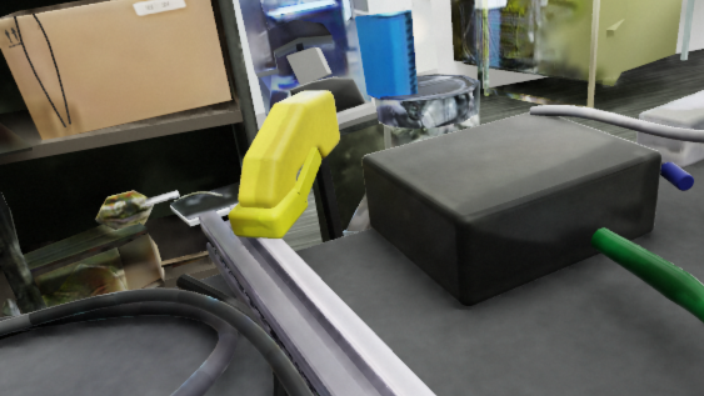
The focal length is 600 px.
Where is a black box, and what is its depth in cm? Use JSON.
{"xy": [438, 209], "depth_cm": 24.4}
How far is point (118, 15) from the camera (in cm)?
122.0
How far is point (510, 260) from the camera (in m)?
0.25
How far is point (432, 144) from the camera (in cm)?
31.2
